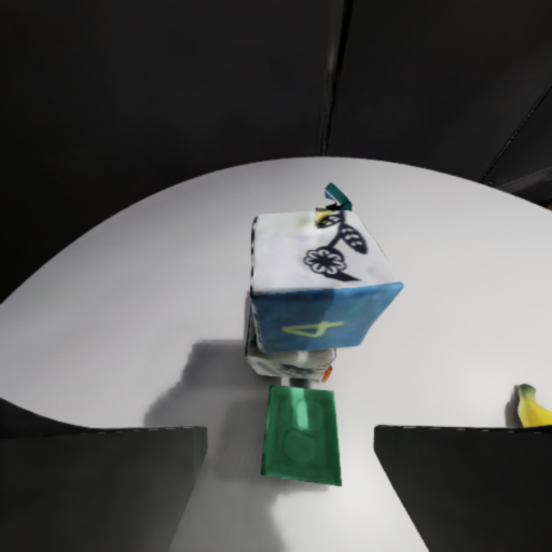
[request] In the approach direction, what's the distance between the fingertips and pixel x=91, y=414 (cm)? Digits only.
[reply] 11.3
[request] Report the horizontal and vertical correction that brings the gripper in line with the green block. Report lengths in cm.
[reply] right: 1.7, down: 5.7
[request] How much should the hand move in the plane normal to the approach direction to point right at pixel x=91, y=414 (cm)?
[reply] left: 20.6, down: 8.7
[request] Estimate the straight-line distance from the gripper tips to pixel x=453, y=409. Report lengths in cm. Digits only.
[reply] 20.3
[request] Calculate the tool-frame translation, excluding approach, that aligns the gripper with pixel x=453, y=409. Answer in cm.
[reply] right: 16.7, down: 6.6
